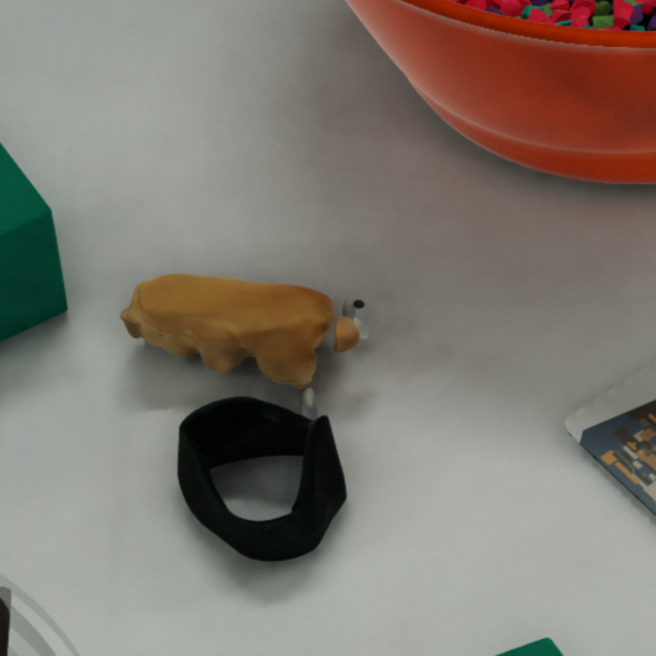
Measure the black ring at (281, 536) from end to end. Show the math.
True span ≈ 3.1 cm
Endpoints: (178, 478), (344, 478)
Apparent span = 344 − 178 = 166 px
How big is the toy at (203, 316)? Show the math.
True span ≈ 3.9 cm
Endpoints: (131, 302), (322, 341)
Apparent span = √((322 − 131)² + (341 − 302)²) = 195 px
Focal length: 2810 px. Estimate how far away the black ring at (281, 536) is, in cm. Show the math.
Depth = focal length × true span / apparent span = 2810 × 3.1 / 166 = 52.5 cm
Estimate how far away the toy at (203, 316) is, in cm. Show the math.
Depth = focal length × true span / apparent span = 2810 × 3.9 / 195 = 56.2 cm
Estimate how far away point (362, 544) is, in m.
0.525
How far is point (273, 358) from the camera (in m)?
0.548
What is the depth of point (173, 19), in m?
0.643
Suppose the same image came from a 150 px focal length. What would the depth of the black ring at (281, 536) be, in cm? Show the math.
Depth = focal length × true span / apparent span = 150 × 3.1 / 166 = 2.8 cm
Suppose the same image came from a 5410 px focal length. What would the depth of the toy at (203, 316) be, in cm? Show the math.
Depth = focal length × true span / apparent span = 5410 × 3.9 / 195 = 108.2 cm
